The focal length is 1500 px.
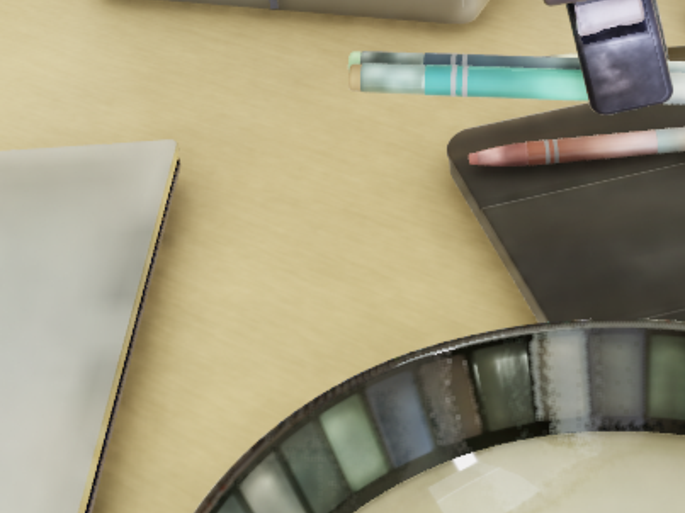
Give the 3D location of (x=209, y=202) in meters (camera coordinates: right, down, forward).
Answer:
(-0.049, -0.020, 0.550)

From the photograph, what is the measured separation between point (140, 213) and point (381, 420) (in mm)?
177

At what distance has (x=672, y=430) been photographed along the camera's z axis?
37.2cm

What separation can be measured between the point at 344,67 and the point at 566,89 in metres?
0.24

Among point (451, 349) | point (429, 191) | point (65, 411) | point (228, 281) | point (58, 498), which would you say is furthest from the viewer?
point (429, 191)

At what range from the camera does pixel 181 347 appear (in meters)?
0.48

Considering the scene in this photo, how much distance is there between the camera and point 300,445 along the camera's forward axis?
0.35 meters

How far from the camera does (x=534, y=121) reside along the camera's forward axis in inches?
21.63

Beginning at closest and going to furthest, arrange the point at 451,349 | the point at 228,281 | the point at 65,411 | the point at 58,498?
the point at 451,349
the point at 58,498
the point at 65,411
the point at 228,281

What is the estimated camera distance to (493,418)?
14.75 inches

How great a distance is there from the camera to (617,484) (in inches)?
14.72

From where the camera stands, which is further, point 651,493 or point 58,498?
point 58,498

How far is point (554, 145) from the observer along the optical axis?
20.48 inches

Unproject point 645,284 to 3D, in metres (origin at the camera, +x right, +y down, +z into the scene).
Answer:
(0.093, 0.009, 0.461)

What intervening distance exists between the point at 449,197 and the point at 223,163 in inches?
3.63

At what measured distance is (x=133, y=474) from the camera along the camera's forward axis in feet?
1.42

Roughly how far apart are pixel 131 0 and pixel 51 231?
0.22m

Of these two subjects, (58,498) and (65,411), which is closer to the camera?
(58,498)

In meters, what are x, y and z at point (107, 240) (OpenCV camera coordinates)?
(-0.078, -0.005, 0.502)

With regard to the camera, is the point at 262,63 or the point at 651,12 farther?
the point at 262,63

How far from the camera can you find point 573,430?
376mm

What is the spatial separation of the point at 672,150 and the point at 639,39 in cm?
14.6

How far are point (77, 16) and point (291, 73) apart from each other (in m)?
0.13
